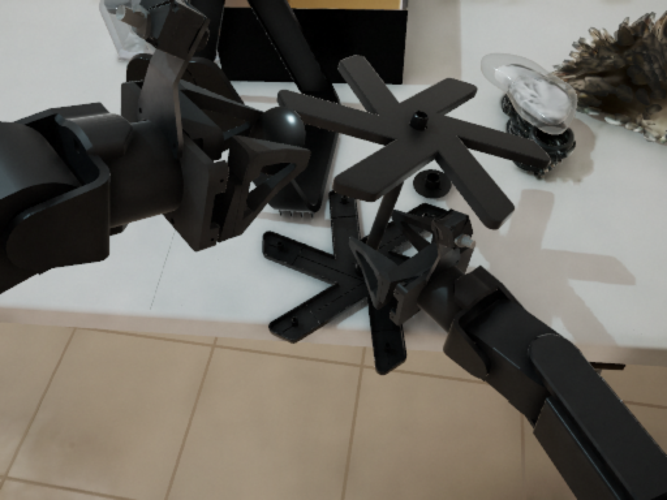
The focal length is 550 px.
Give me the range from the camera to the black round cap @ 438,180.
Depth: 71.8 cm.
Taking 20 cm as the threshold, is point 235,199 beyond it from the camera? True or false?
True
Now determine: point 25,160 or point 609,488, which is farther from the camera?
Probably point 609,488.
How far does the black round cap @ 438,180 sit from point 559,344?
Around 29.8 cm, point to point.
Is it point 269,52 or point 68,12 that's farther from the camera?
Point 68,12 is further.
How far is it from point 609,488 over to point 25,160?
43.8 cm
